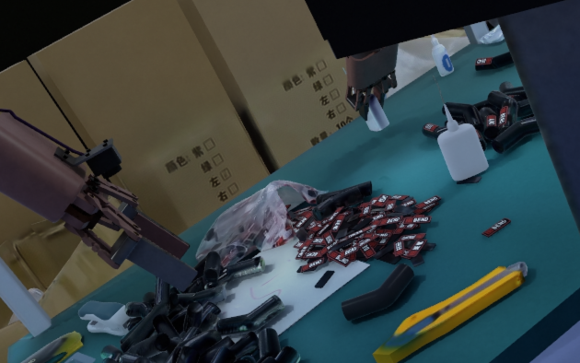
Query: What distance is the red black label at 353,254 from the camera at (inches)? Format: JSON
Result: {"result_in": 34.8}
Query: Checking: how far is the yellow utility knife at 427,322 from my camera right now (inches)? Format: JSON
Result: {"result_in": 26.7}
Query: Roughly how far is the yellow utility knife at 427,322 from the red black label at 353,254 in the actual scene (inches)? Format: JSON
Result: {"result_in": 8.5}
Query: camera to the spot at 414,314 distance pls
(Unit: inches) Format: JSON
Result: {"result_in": 27.6}
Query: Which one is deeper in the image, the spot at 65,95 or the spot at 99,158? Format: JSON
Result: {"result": "spot at 65,95"}
